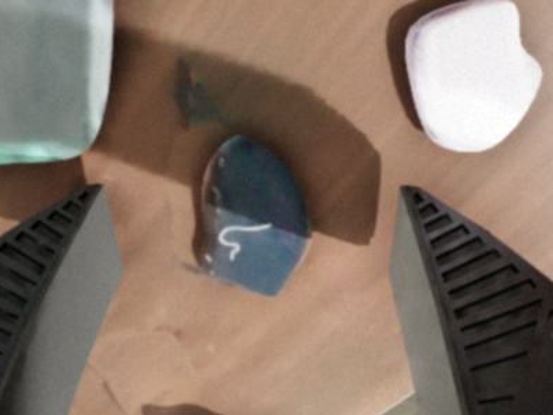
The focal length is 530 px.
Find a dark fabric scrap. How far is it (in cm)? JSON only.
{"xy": [256, 181], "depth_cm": 12.3}
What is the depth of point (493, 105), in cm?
11.1
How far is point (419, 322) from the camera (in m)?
0.097
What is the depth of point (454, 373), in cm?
7.3
